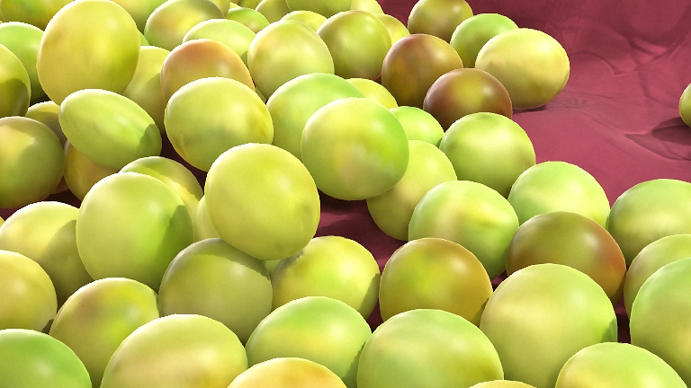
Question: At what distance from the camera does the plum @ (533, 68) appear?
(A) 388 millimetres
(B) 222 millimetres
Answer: (A) 388 millimetres

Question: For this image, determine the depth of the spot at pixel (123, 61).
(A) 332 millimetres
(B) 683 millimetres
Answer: (A) 332 millimetres

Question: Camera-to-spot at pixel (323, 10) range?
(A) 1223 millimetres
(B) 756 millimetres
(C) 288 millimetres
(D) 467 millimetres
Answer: (D) 467 millimetres

